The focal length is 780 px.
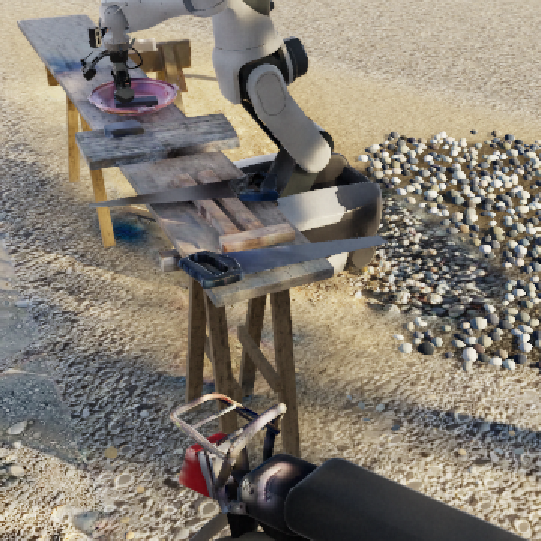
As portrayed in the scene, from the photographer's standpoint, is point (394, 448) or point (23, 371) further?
point (23, 371)

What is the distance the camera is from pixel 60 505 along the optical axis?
225.1cm

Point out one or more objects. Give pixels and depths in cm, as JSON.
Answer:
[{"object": "wooden plank", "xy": [272, 235], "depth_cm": 202.4}, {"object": "black handled handsaw", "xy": [236, 271], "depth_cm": 188.7}, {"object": "pink shallow container", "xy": [167, 96], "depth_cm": 283.2}, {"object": "weathered grey wooden board", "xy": [218, 136], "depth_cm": 253.1}]

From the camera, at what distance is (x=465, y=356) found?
284.7 centimetres

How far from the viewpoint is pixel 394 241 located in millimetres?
3553

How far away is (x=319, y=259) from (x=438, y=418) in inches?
35.99

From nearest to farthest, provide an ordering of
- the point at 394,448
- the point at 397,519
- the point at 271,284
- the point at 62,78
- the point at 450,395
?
the point at 397,519 → the point at 271,284 → the point at 394,448 → the point at 450,395 → the point at 62,78

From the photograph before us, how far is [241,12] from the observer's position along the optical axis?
8.892ft

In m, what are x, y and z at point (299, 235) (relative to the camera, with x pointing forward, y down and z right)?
(2.081, -0.091, 0.078)

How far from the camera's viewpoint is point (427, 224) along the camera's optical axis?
3.69 meters

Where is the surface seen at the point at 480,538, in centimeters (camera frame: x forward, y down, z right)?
(131.0, 46.1, 36.3)

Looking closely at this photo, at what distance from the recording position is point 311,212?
9.964 feet

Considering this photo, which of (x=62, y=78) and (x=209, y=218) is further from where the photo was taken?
(x=62, y=78)

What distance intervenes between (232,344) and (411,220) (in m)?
1.25

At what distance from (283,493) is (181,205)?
3.415ft

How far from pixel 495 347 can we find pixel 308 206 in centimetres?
88.5

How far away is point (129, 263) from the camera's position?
3379mm

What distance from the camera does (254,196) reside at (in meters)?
2.21
